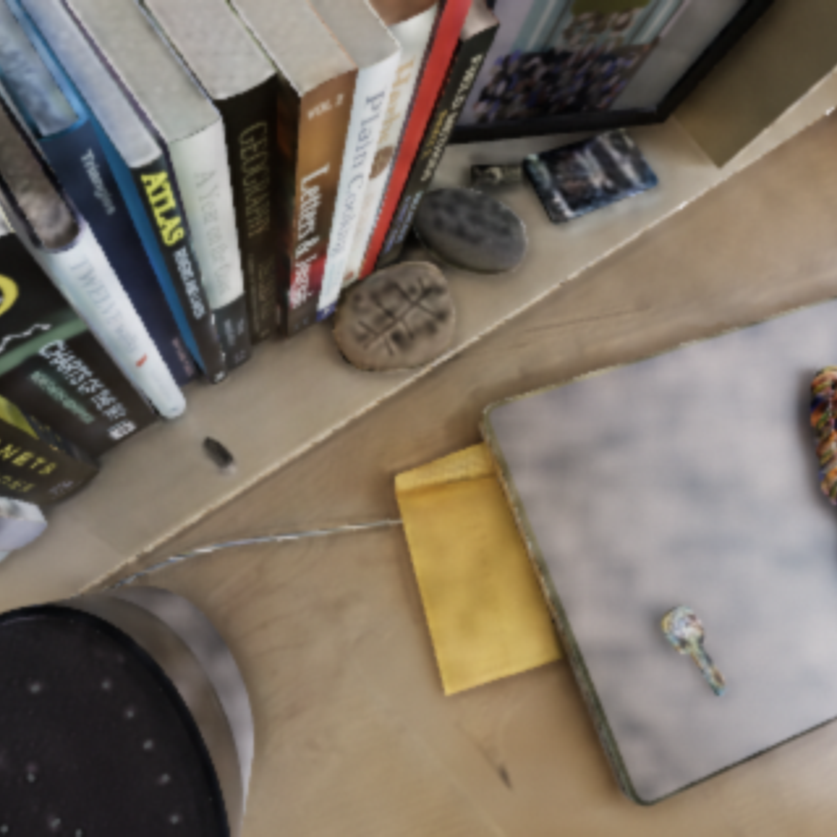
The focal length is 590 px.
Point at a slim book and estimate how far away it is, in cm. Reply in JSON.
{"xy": [9, 139], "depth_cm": 18.0}
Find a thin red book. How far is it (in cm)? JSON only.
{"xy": [445, 11], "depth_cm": 19.7}
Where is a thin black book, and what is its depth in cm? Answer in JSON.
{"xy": [464, 61], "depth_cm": 22.7}
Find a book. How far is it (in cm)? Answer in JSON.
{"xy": [304, 218], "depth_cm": 24.9}
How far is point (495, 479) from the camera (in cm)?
38.4
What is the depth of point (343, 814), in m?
0.34
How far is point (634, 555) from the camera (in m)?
0.37
